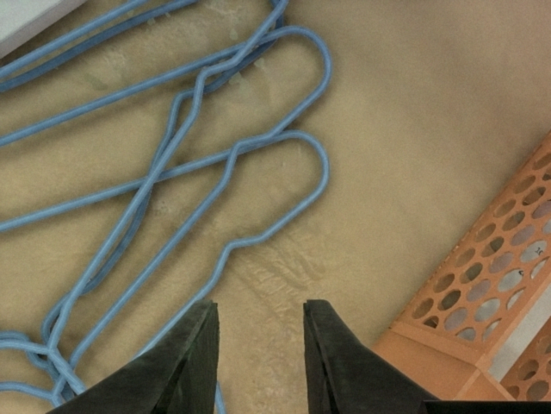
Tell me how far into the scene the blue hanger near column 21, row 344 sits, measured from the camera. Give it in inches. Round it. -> I'd say 11 in.
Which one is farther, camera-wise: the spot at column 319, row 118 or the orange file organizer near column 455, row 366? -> The spot at column 319, row 118 is further.
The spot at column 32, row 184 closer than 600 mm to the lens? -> yes
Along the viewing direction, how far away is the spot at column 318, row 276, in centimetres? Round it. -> Roughly 35 cm.
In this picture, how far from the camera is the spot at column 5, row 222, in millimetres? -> Somewhere near 294 mm.
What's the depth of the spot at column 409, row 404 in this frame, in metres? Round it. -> The depth is 0.08 m.
